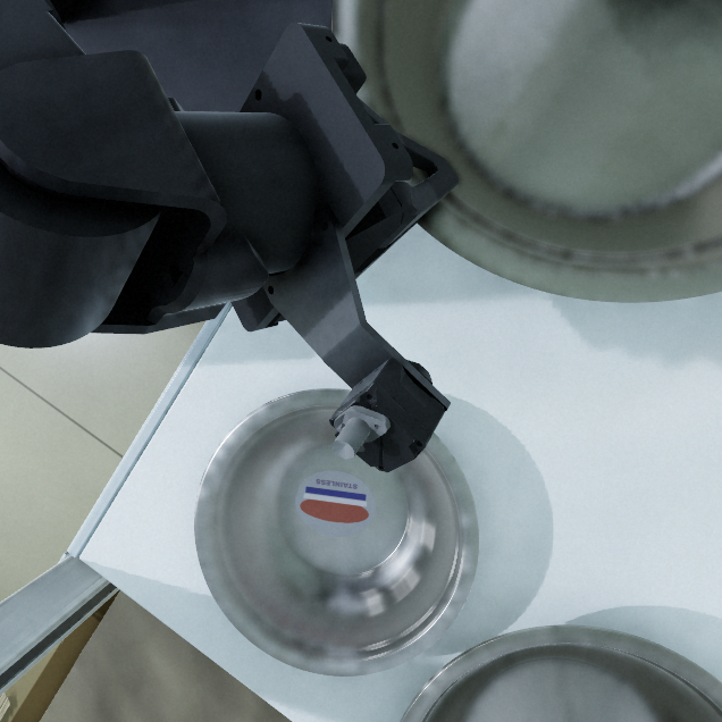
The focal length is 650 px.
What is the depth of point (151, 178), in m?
0.162
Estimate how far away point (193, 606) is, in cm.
45.1
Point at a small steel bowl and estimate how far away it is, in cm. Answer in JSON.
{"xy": [305, 584], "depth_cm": 42.8}
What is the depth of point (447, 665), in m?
0.365
